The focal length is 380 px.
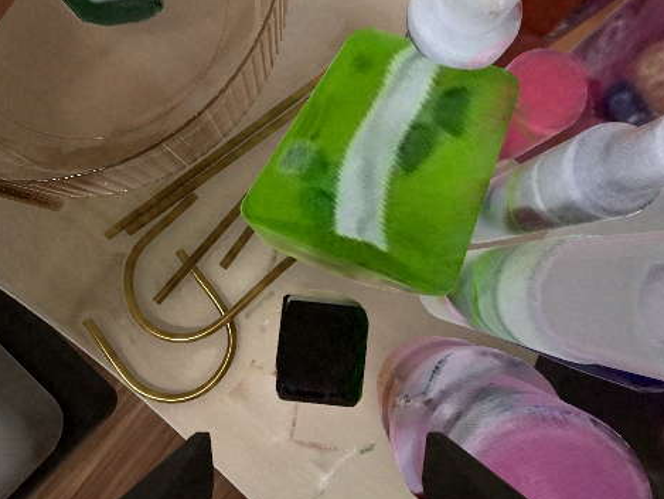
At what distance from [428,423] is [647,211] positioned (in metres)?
0.127

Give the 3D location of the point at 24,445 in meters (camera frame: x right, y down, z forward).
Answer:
(-0.265, 0.169, 0.307)

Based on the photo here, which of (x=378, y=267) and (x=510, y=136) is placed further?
(x=510, y=136)

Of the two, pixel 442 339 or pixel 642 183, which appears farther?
pixel 442 339

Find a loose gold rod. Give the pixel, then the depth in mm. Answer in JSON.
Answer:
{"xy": [222, 224], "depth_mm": 217}

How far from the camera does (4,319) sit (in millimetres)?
381

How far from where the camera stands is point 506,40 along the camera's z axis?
149mm

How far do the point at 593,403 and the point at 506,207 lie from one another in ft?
0.333

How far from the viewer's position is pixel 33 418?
0.318 meters

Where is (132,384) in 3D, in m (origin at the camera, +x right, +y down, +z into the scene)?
(-0.116, 0.079, 0.212)

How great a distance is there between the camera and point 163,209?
220 mm

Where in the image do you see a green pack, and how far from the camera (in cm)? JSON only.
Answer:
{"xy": [418, 183], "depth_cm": 14.1}

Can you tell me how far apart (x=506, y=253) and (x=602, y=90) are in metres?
0.085

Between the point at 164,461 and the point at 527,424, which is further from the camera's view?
the point at 527,424

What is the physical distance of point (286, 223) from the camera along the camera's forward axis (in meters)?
0.144

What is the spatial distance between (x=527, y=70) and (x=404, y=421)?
0.500 feet

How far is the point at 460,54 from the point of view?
147mm

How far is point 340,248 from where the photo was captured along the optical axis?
0.474 feet

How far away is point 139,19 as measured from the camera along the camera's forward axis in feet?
0.680
